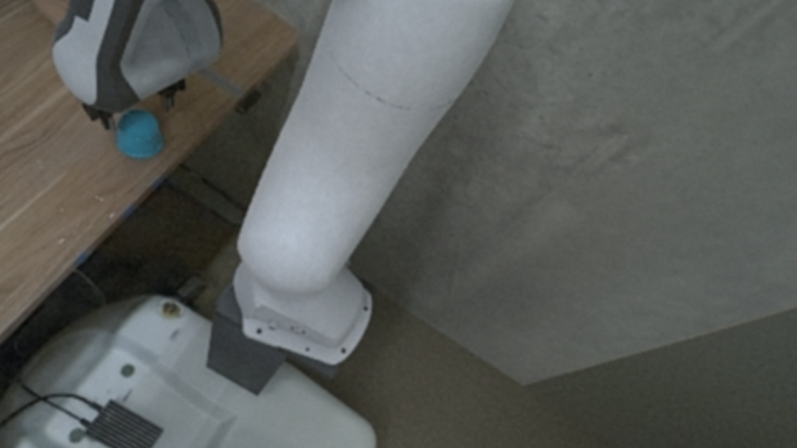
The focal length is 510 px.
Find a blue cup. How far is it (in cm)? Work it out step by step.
Position in the image: (143, 125)
Endpoints: (139, 109), (139, 158)
Apparent size = 158 − 109 = 49 px
True size ≈ 7.9 cm
Depth = focal length × true size / apparent size = 510 × 7.9 / 49 = 82.2 cm
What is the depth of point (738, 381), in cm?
127.9
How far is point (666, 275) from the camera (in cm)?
112.4
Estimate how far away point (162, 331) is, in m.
1.219
